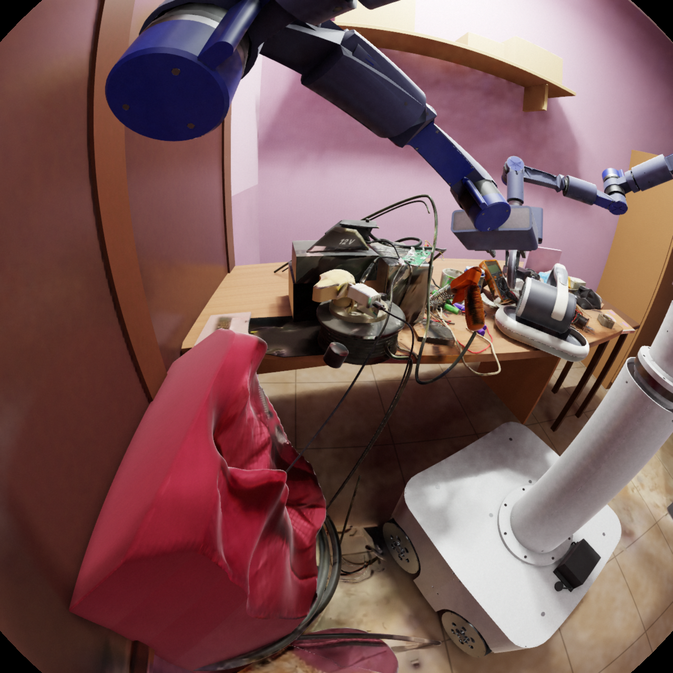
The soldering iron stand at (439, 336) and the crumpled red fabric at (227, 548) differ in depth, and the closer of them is the crumpled red fabric.
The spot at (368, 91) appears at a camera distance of 18.4cm.
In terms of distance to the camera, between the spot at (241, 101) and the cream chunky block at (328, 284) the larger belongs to the spot at (241, 101).
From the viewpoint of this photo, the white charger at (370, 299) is 49.6cm away.
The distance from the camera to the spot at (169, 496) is 24.0cm.
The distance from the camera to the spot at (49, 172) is 17.9cm.
